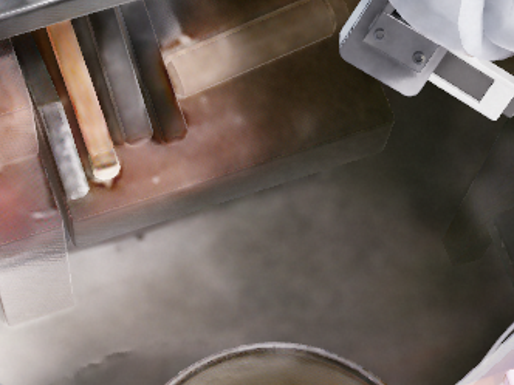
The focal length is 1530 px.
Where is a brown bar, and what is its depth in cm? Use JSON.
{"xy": [299, 25], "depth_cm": 154.6}
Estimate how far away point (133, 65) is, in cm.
156.8
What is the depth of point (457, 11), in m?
0.57
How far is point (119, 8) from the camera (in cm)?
155.4
